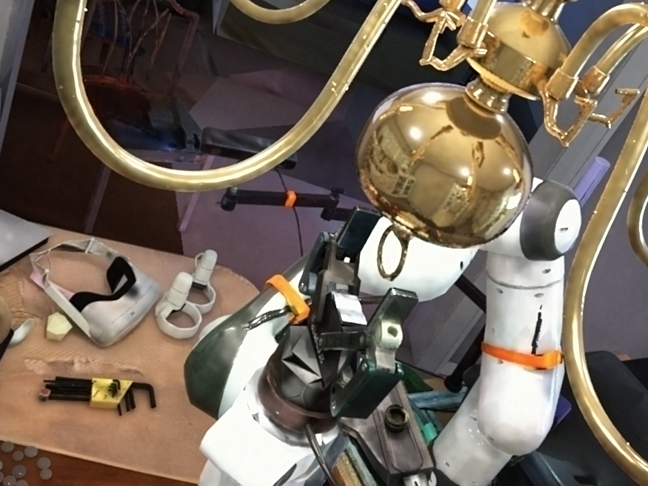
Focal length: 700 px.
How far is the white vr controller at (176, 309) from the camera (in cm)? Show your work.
Physical size ≈ 11.3 cm
Endpoints: (171, 286), (183, 337)
Apparent size = √((183 - 171)² + (337 - 286)²) = 52 px
Distance = focal length · physical size / apparent size = 700 · 11.3 / 52 = 152.1 cm
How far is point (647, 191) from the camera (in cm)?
46.8
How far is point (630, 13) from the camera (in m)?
0.34
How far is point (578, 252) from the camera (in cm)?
34.5
